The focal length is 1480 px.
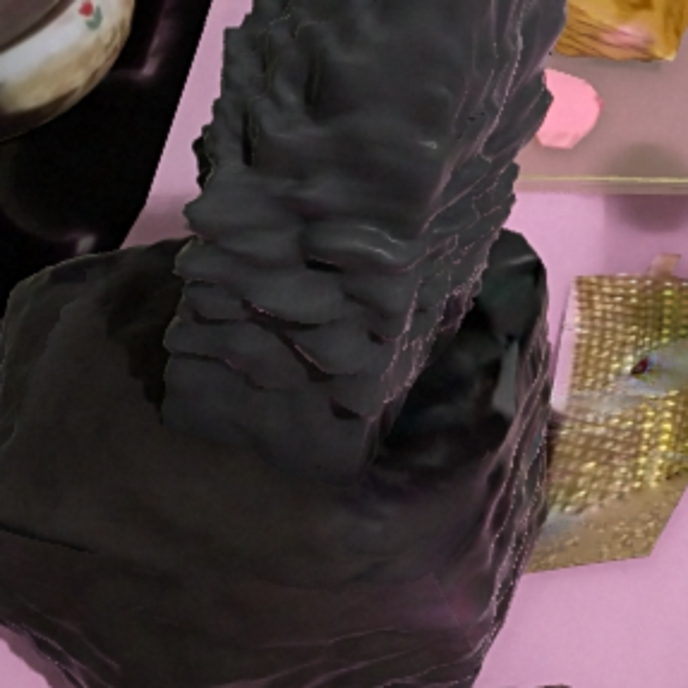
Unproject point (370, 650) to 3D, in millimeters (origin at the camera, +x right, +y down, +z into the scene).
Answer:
(9, 98, 482)

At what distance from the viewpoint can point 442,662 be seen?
49.6 centimetres

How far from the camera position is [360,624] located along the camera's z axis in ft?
1.53

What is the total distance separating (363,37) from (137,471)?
189 millimetres

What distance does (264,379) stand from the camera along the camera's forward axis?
0.42 metres

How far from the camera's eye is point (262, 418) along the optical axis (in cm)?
43.6

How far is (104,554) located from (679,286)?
289 millimetres

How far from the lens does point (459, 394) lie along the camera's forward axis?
1.472 feet

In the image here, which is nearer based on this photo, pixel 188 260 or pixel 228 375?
pixel 188 260

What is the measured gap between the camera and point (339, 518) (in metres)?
0.44

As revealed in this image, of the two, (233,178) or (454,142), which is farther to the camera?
(233,178)

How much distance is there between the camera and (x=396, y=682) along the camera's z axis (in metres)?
0.50

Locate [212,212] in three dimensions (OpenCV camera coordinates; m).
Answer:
(-0.033, -0.033, 0.370)

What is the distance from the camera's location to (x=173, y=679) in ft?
1.58

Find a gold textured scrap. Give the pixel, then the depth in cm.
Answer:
(610,451), 59.3 cm

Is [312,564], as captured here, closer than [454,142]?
No

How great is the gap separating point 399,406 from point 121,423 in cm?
9.2

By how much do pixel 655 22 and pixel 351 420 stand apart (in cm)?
34.2
